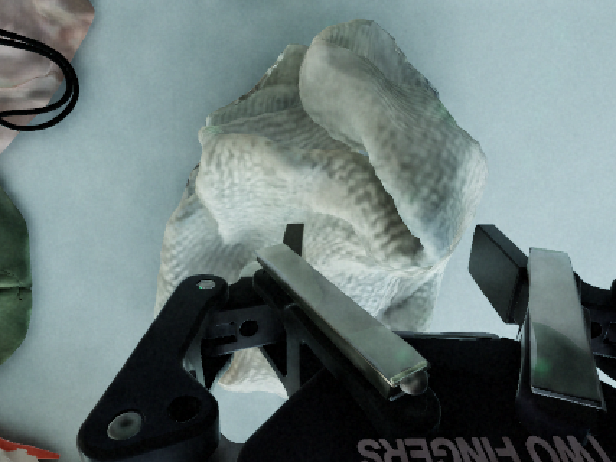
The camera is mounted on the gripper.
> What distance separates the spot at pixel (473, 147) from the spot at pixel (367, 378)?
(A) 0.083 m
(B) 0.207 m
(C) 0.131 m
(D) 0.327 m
(C) 0.131 m
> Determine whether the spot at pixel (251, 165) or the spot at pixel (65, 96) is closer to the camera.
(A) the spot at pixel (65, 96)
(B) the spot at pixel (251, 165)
(B) the spot at pixel (251, 165)
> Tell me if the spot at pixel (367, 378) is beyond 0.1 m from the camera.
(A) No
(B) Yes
(A) No
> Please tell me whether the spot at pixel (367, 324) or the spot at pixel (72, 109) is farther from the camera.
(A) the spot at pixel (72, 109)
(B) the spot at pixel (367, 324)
(A) the spot at pixel (72, 109)
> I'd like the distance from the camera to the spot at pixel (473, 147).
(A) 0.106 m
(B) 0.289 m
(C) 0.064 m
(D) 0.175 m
(D) 0.175 m
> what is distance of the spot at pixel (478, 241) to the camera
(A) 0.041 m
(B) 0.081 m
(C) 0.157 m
(C) 0.157 m
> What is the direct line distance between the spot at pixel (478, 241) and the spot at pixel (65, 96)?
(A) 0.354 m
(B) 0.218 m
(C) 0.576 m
(B) 0.218 m
